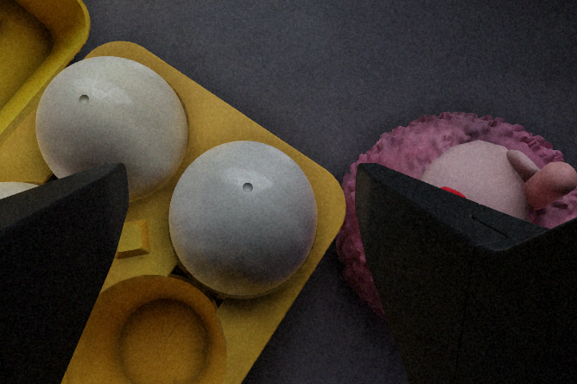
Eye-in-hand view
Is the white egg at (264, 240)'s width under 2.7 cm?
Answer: no
